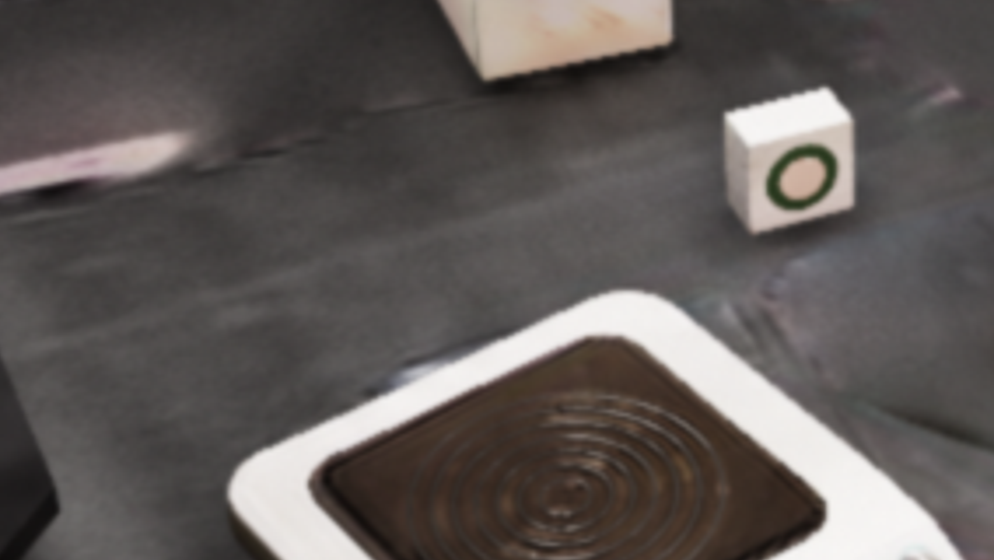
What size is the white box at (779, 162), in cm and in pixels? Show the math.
True span: about 4.2 cm
Edges: (728, 176), (850, 145)
Span in pixels = sqrt((850 - 728)^2 + (176 - 145)^2) = 126 px
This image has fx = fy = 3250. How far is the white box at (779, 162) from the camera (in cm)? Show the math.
Distance = focal length * true span / span in pixels = 3250 * 4.2 / 126 = 108.3 cm
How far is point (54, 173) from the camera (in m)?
1.114
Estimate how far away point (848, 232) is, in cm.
107.1
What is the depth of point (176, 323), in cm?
104.1
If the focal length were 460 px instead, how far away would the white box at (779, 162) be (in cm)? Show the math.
Distance = focal length * true span / span in pixels = 460 * 4.2 / 126 = 15.3 cm
